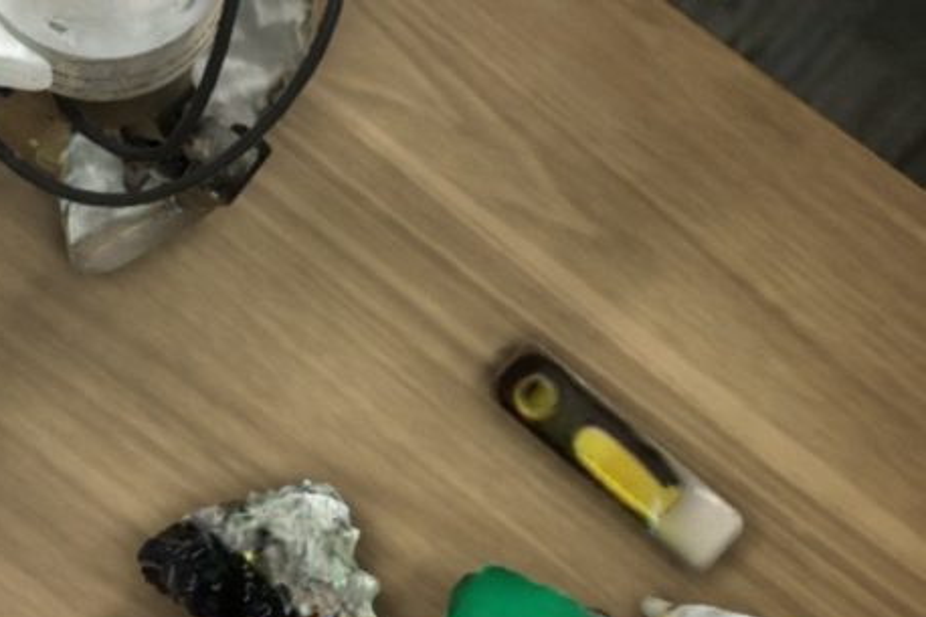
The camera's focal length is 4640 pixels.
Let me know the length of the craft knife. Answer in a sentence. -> Physically, the craft knife is about 0.3 feet in length.
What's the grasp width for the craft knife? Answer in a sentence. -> To fit around the craft knife, the fingers should spread 0.1 feet.
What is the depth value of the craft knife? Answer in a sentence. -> The distance between the lens and the craft knife is 5.6 feet.
